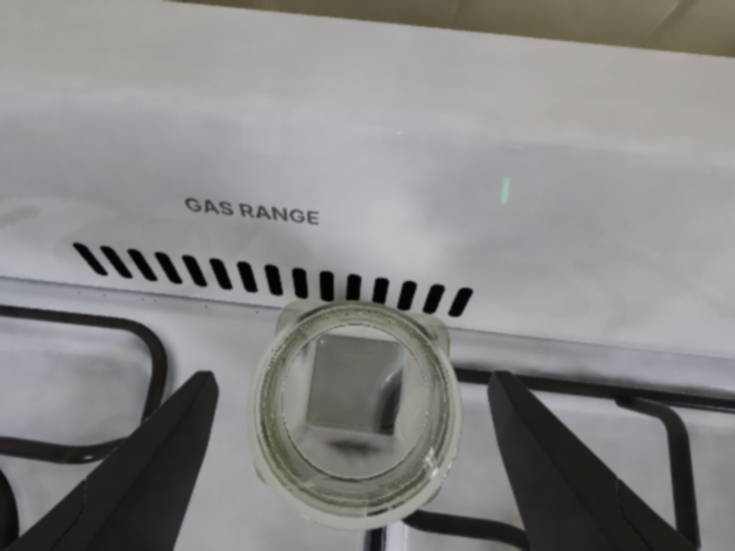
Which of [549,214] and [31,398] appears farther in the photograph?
[31,398]

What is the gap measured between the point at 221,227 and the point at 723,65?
150 mm

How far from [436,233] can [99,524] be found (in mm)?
106

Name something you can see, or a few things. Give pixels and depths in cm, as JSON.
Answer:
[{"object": "container", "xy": [331, 391], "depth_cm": 15.9}, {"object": "black stove grate", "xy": [159, 380], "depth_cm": 16.6}]

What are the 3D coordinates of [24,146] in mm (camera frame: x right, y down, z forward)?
(-101, -38, 102)

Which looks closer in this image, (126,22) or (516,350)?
(126,22)

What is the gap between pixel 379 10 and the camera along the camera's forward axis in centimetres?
15.3

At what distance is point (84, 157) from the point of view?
103 millimetres

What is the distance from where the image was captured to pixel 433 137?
91mm

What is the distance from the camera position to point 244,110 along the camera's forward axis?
8.9 centimetres

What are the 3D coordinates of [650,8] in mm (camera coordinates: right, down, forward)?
(112, -106, 145)

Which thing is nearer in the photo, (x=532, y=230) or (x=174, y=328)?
(x=532, y=230)

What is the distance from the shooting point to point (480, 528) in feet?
0.434

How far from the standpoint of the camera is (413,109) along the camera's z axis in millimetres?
89

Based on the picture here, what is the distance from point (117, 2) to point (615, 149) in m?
0.134

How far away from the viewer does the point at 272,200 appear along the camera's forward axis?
0.364ft

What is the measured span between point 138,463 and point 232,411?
9.8cm

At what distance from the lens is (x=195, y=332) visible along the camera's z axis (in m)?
0.172
